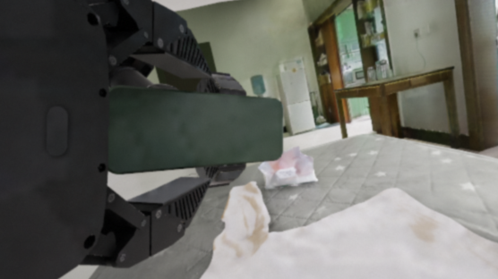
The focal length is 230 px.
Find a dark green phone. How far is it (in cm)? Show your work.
Location: (216, 135)
Opposite edges: (195, 91), (195, 167)
Size in the image = 167 - 91 = 76 px
Actual size: about 6.7 cm
Depth = focal length * actual size / size in the image = 230 * 6.7 / 76 = 20.3 cm
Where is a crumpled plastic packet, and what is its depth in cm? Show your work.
Location: (298, 167)
Opposite edges: (263, 173), (313, 162)
Size in the image = sqrt((313 - 263)^2 + (173 - 162)^2) = 51 px
Actual size: about 11.1 cm
Depth = focal length * actual size / size in the image = 230 * 11.1 / 51 = 50.1 cm
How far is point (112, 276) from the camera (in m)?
0.309
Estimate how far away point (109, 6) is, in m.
0.097
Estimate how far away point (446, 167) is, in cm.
41.2
